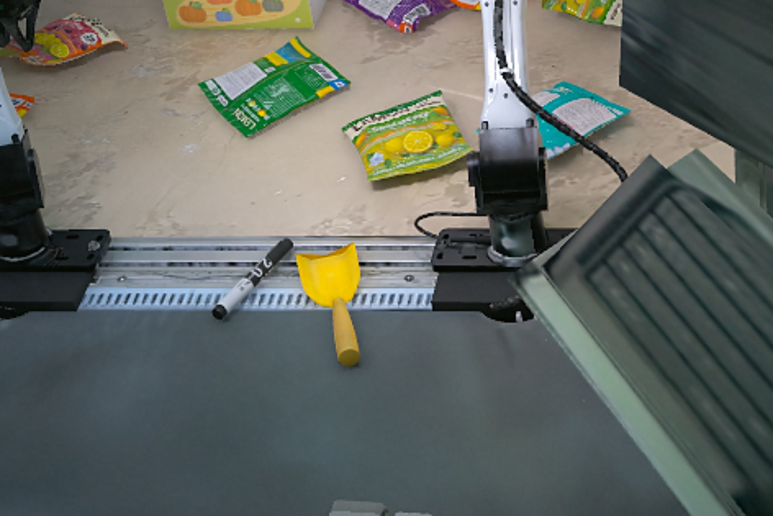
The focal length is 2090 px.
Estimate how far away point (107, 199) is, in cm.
261.9
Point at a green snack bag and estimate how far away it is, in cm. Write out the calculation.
Position in the image: (292, 86)
Endpoints: (219, 111), (323, 59)
Size in pixels = sqrt((323 - 219)^2 + (111 - 59)^2) = 116 px
True size ≈ 15.7 cm
Depth = focal length * true size / size in pixels = 2090 * 15.7 / 116 = 282.9 cm
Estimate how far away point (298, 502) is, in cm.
215.4
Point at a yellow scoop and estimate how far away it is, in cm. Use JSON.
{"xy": [328, 285], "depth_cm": 242.7}
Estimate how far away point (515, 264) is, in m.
2.381
